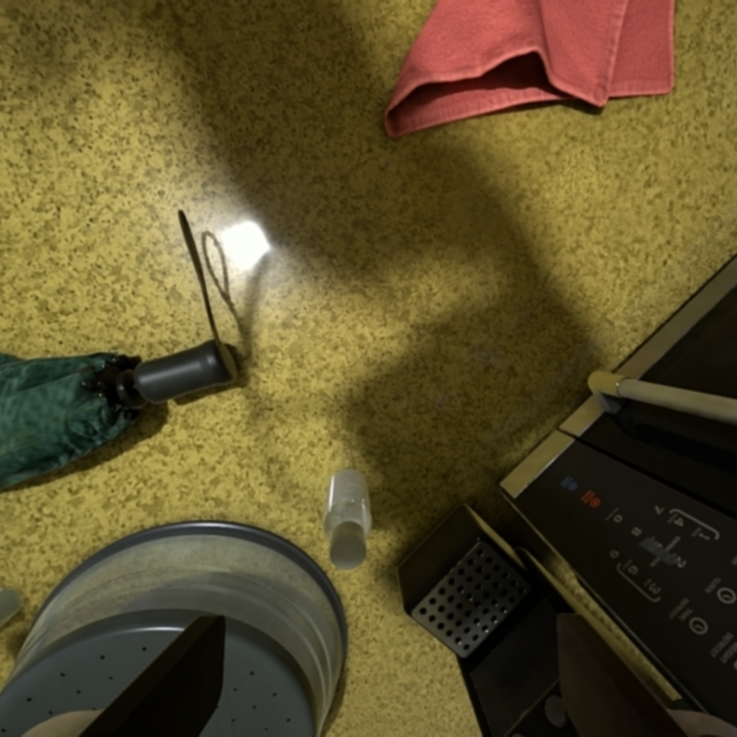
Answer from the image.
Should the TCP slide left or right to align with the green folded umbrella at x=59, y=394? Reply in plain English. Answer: To line up with the green folded umbrella at x=59, y=394, the gripper must shift left.
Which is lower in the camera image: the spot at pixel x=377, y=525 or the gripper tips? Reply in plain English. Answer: In the camera image, the gripper tips appear lower than the spot at pixel x=377, y=525.
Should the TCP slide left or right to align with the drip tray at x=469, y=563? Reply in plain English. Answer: To line up with the drip tray at x=469, y=563, the gripper must shift right.
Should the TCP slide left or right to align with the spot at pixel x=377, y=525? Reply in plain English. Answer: To line up with the spot at pixel x=377, y=525, the gripper must shift left.
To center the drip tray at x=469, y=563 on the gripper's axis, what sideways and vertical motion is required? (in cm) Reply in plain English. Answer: To center the drip tray at x=469, y=563 on the tool axis, the gripper moves 5.7cm right and 6.1cm down.
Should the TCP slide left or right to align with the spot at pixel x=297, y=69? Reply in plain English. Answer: To line up with the spot at pixel x=297, y=69, the gripper must shift left.
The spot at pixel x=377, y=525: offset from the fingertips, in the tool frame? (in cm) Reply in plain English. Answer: In the end effector's own frame, reaching the spot at pixel x=377, y=525 takes a move of 2.2cm left, 4.3cm down and 23.1cm forward.
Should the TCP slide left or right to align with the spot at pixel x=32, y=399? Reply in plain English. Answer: To line up with the spot at pixel x=32, y=399, the gripper must shift left.
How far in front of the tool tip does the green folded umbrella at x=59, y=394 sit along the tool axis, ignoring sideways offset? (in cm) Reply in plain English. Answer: The forward offset of the green folded umbrella at x=59, y=394 from the gripper's fingertips along the gripper's pointing direction is 11.0cm.
